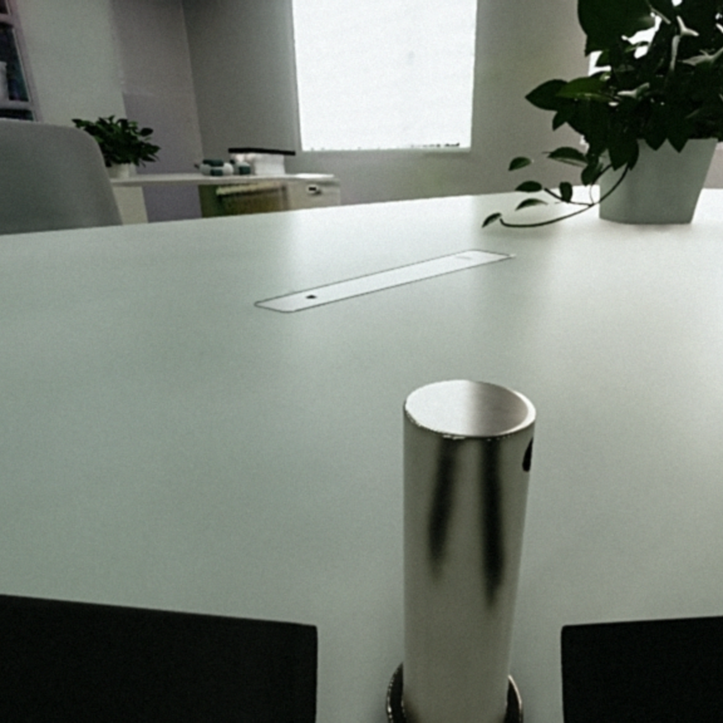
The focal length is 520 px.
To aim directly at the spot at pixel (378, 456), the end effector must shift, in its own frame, up.
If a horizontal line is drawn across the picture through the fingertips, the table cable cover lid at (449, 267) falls above it.
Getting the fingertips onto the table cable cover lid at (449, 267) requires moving 3.8 cm right, 18.2 cm up and 39.6 cm forward.
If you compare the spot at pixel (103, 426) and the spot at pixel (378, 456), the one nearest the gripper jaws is the spot at pixel (378, 456).
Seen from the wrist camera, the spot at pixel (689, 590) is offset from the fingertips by 6.4 cm right.
